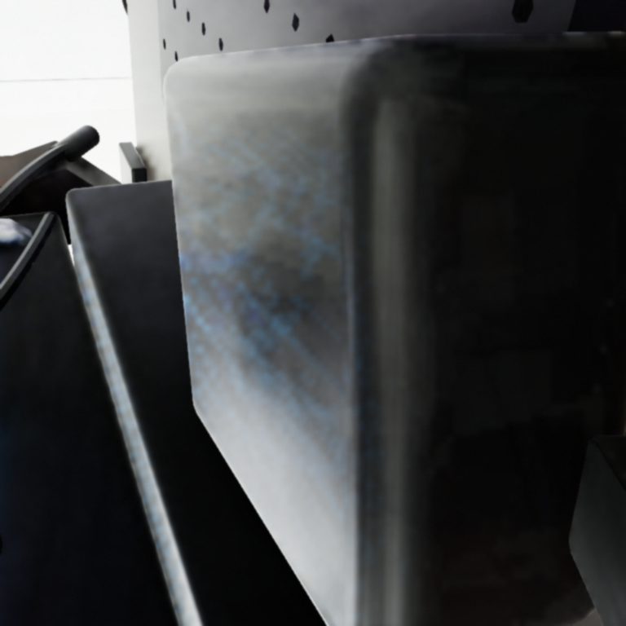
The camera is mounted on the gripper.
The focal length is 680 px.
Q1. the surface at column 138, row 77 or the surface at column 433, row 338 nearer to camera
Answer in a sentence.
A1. Checking the surface at column 138, row 77 against the surface at column 433, row 338, the one with less depth is the surface at column 433, row 338.

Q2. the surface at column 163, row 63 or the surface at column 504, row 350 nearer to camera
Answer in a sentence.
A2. Checking the surface at column 163, row 63 against the surface at column 504, row 350, the one with less depth is the surface at column 504, row 350.

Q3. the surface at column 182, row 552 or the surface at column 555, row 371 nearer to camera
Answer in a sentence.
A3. Checking the surface at column 182, row 552 against the surface at column 555, row 371, the one with less depth is the surface at column 555, row 371.

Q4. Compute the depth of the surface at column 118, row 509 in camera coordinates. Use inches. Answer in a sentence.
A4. In camera coordinates, the surface at column 118, row 509 has a depth of 8.9 inches.

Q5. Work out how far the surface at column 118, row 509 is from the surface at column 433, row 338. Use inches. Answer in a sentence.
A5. Taking depth into account, the surface at column 118, row 509 and the surface at column 433, row 338 are 6.8 inches apart.

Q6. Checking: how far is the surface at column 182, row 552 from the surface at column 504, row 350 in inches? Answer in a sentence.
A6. In the real scene, the surface at column 182, row 552 and the surface at column 504, row 350 are separated by 4.7 inches, point to point.

